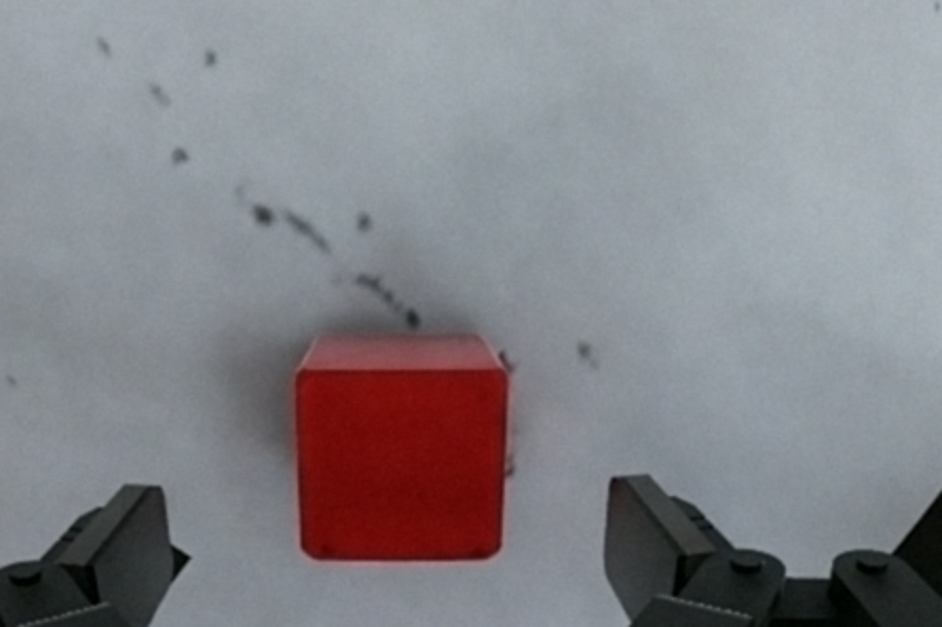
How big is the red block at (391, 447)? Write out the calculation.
Real span ≈ 4.7 cm
Edge pixels: (296, 447), (506, 447)
Apparent span = 506 - 296 = 210 px
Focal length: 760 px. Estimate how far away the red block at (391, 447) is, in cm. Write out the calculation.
Distance = focal length * real span / apparent span = 760 * 4.7 / 210 = 17.0 cm
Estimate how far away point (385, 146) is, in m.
0.206
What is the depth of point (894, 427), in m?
0.212
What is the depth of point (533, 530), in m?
0.218
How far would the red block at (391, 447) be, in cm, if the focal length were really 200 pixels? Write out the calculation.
Distance = focal length * real span / apparent span = 200 * 4.7 / 210 = 4.5 cm
